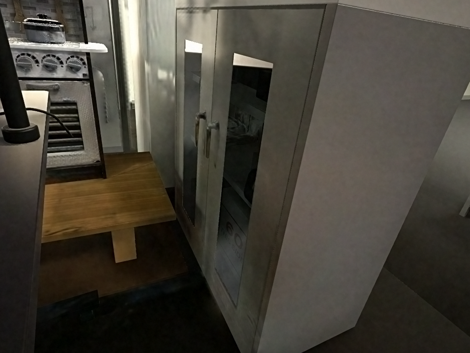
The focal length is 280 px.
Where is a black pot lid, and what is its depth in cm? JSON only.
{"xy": [42, 20], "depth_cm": 96.6}
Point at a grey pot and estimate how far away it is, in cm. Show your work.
Pixel: (47, 31)
Endpoints: (43, 43), (44, 25)
Size in the image = √((44 − 43)² + (43 − 25)²) = 18 px
Physical size ≈ 6.0 cm
Depth = focal length × physical size ÷ size in the image = 280 × 6.0 ÷ 18 = 93.3 cm
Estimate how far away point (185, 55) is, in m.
1.090
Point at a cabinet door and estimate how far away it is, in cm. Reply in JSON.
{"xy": [198, 35], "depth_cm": 93.3}
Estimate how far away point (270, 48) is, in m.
0.583
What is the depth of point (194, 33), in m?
0.965
